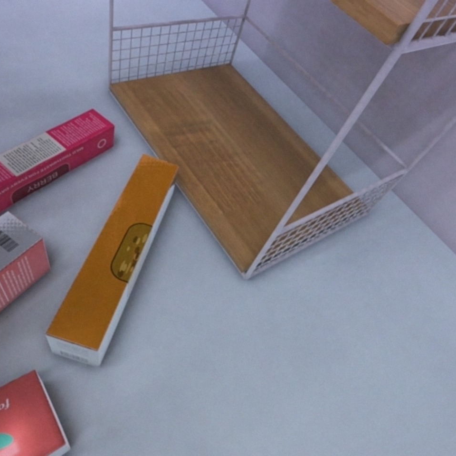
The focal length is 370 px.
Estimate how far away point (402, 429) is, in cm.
31.7
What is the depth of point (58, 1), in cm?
56.5
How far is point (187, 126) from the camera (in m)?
0.450
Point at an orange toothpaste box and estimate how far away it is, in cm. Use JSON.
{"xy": [147, 189], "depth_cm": 34.3}
